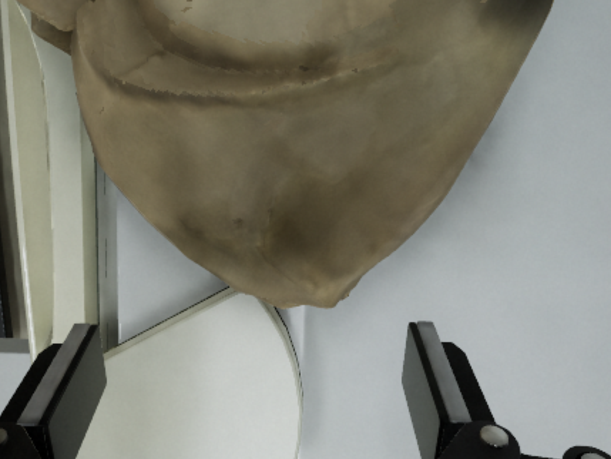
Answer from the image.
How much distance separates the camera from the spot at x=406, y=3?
13.7 centimetres
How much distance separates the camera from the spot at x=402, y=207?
16.5 centimetres
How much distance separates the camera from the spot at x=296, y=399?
21.0 centimetres
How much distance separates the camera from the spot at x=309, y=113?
13.9 centimetres
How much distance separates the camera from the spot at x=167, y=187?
15.7 centimetres
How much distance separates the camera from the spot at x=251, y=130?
14.2 centimetres
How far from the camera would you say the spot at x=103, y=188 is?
21.6 centimetres
